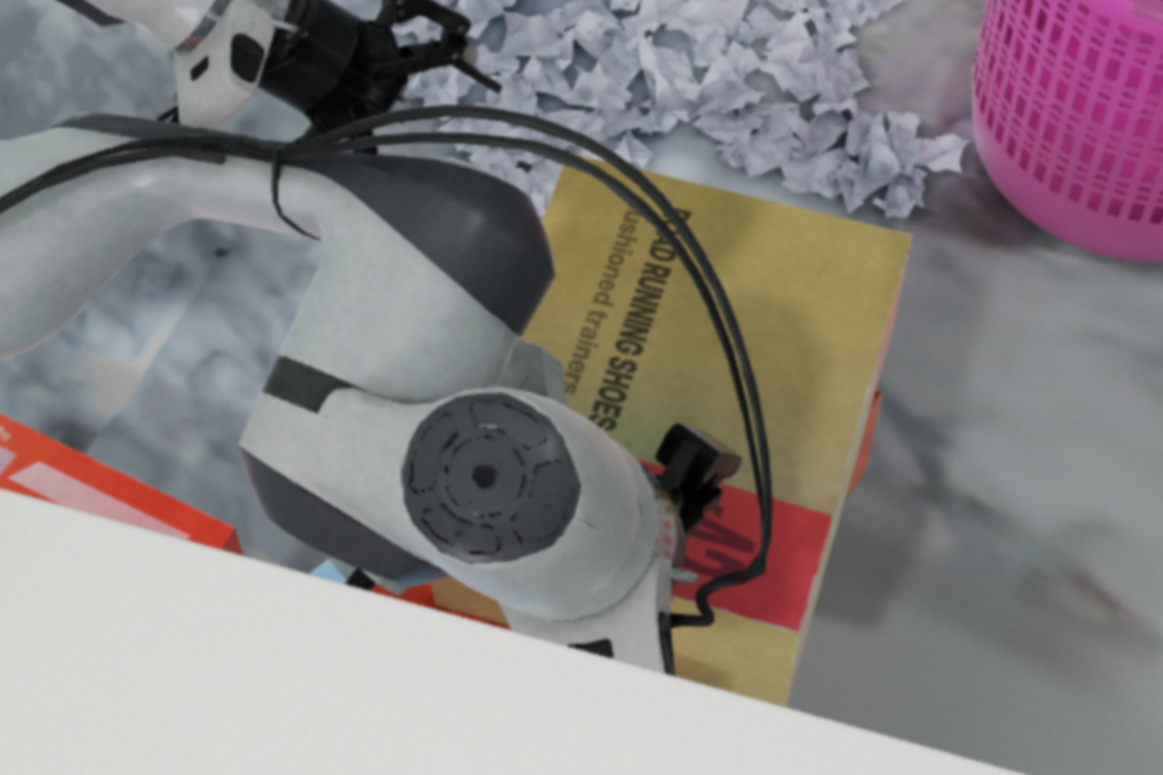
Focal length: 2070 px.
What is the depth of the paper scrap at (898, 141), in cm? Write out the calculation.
Real span: about 9.4 cm
Edges: (848, 128), (960, 157)
Apparent span = sqrt((960 - 848)^2 + (157 - 128)^2) = 116 px
Distance = focal length * real span / apparent span = 2070 * 9.4 / 116 = 167.7 cm
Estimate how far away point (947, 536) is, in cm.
155.2
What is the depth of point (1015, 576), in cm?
152.8
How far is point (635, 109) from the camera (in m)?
1.80
